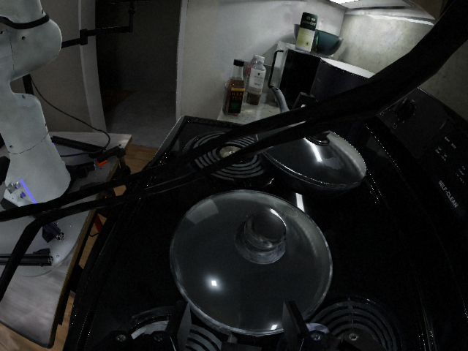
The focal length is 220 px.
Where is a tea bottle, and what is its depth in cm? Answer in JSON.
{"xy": [232, 96], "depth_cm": 73.1}
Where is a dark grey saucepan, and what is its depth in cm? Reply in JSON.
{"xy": [233, 338], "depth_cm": 16.5}
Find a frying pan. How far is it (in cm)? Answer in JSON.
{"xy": [306, 186], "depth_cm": 37.3}
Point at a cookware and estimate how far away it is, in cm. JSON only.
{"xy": [219, 275], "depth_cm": 19.1}
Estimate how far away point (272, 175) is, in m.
0.426
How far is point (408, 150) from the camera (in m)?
0.371
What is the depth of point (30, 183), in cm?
31.9
